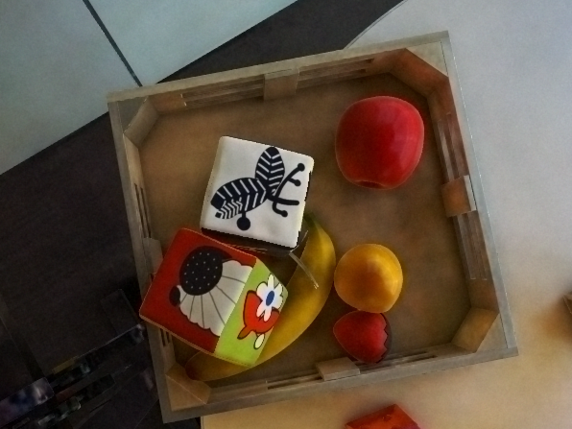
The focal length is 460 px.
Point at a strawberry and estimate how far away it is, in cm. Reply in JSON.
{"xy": [374, 341], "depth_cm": 39.0}
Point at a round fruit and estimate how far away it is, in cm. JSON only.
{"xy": [365, 281], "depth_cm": 37.3}
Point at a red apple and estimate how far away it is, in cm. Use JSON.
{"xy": [387, 148], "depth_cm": 36.4}
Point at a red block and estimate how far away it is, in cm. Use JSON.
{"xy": [382, 428], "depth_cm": 40.1}
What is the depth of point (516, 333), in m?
0.435
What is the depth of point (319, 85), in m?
0.444
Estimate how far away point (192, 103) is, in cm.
43.4
